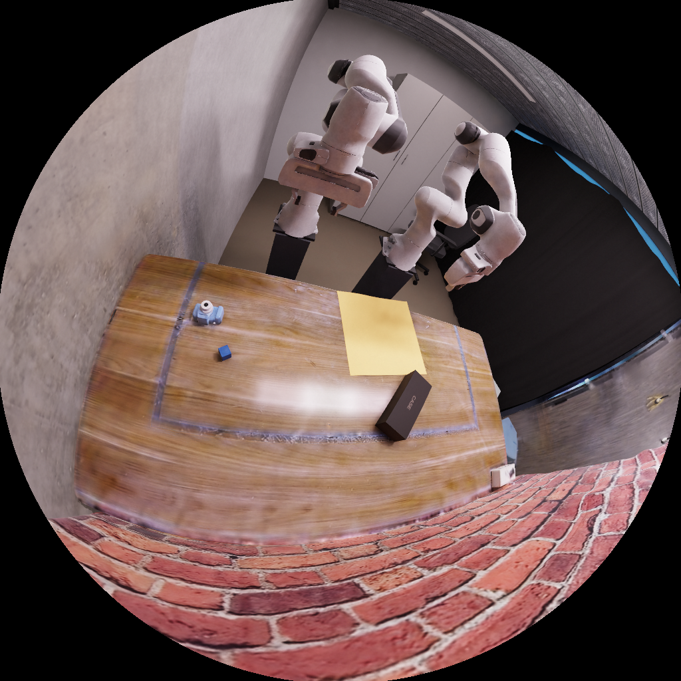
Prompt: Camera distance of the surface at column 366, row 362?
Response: 28 inches

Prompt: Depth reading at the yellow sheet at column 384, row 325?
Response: 32 inches

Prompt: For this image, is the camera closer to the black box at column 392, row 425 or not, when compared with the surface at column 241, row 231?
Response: yes

